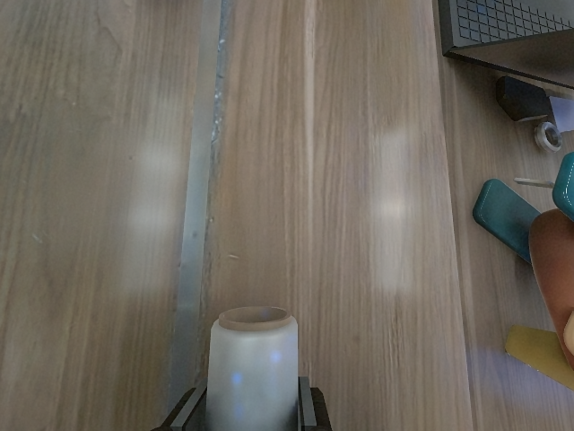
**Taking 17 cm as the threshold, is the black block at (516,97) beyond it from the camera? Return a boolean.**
true

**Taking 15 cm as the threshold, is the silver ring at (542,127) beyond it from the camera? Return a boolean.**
true

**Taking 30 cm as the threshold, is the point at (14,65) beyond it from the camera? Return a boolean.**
false

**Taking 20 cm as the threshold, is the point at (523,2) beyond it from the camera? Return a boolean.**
true

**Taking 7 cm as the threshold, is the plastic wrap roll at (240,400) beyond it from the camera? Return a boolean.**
true

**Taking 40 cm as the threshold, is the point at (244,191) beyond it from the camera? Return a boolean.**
false

